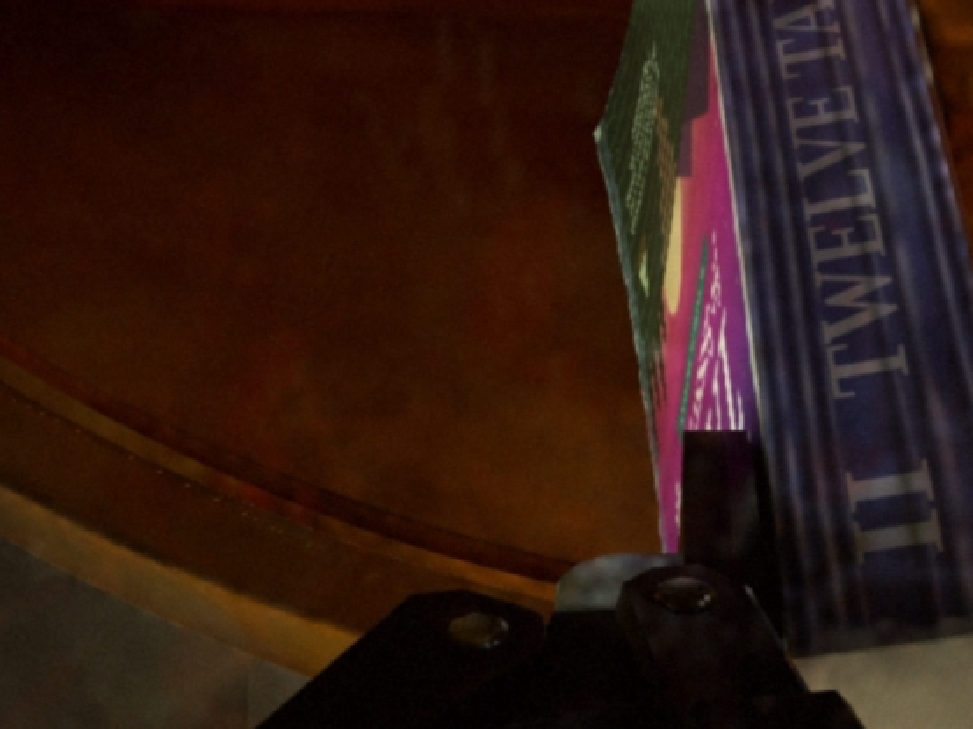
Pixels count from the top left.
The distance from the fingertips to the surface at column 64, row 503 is 8 inches.
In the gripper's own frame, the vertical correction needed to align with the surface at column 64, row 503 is 2 inches down.
